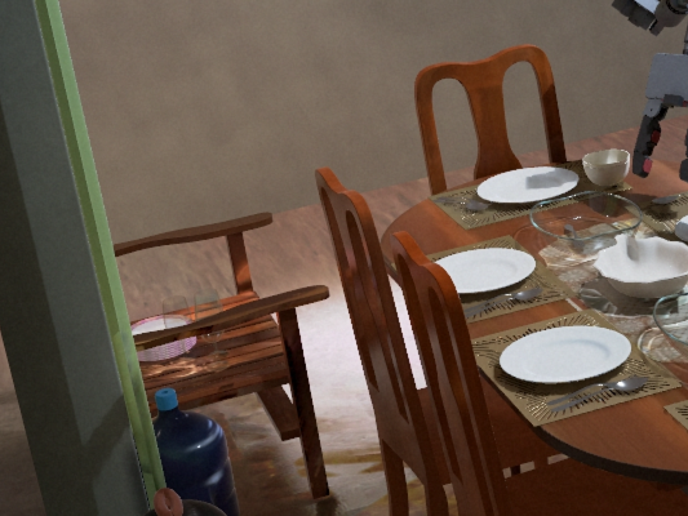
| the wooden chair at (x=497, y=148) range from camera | 4.71 m |
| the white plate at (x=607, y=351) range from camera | 3.51 m |
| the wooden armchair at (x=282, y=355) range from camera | 4.83 m |
